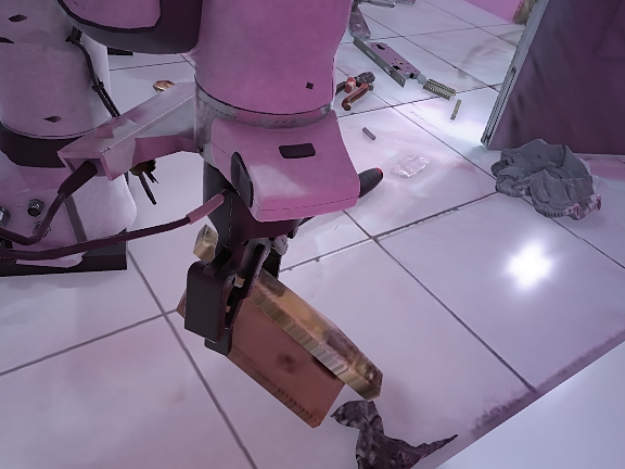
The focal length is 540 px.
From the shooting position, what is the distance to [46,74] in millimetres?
489

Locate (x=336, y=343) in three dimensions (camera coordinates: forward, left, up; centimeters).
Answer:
(49.5, -2.2, -10.0)

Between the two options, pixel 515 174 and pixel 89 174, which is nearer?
pixel 89 174

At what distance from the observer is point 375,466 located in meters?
0.477

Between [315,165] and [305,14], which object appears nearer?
[305,14]

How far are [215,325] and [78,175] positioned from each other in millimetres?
133

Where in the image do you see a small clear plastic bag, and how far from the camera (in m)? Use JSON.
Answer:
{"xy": [408, 168], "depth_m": 0.884}

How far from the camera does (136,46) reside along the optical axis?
303 millimetres

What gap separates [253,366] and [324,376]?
7.1 cm

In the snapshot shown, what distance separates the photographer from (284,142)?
310mm

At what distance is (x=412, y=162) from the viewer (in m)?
0.903

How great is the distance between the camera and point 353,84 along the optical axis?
1.077 meters

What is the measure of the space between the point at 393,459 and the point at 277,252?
213 mm

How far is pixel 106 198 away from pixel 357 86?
0.650 m

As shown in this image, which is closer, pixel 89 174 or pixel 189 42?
pixel 189 42

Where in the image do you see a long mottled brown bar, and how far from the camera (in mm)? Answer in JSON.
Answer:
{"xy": [290, 347], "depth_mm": 471}

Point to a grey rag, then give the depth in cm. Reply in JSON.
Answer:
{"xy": [539, 178], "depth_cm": 83.9}

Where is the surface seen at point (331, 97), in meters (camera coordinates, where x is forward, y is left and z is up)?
(0.327, -0.011, 0.083)

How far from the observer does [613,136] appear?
99.1 cm

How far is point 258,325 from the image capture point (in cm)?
46.5
